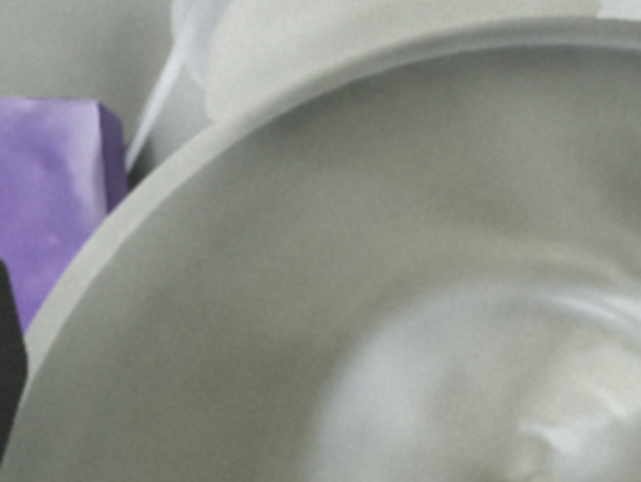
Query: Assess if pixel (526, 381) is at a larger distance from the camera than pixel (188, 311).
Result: yes
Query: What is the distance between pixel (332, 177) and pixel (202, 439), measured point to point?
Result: 0.075 meters
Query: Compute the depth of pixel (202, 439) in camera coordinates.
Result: 0.217 meters
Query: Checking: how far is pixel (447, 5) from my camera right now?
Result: 0.151 meters
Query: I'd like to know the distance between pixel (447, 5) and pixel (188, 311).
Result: 0.075 meters
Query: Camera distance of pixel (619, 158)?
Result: 0.183 meters
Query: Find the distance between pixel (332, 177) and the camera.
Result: 0.177 meters
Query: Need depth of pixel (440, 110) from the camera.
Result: 0.163 meters
